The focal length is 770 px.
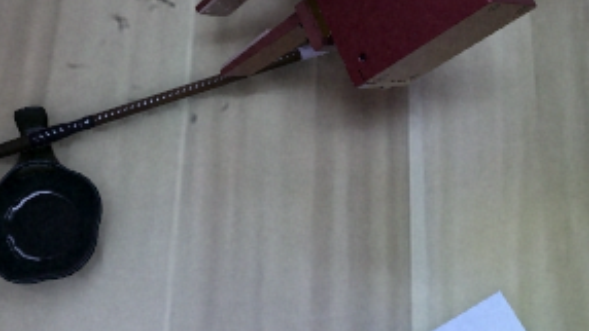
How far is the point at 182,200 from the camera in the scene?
0.45 metres

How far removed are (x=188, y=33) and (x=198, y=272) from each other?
0.15 m

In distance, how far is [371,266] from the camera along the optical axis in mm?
455

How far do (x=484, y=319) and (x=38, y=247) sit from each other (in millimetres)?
257

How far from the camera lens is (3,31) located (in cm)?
46.7

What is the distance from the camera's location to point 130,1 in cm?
48.0

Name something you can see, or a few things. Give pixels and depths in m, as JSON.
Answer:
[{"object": "black ink pot", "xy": [29, 229], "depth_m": 0.434}]

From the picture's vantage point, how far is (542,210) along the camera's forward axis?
0.47 meters

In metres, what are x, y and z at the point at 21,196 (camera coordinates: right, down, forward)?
(-0.159, 0.018, 0.437)

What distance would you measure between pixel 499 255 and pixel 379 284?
0.07 metres

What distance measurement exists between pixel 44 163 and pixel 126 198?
52 millimetres

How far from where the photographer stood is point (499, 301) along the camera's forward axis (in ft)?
1.49

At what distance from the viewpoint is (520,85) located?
19.34 inches

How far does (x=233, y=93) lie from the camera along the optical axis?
472mm

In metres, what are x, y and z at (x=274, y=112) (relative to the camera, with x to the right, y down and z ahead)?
(-0.013, -0.033, 0.471)
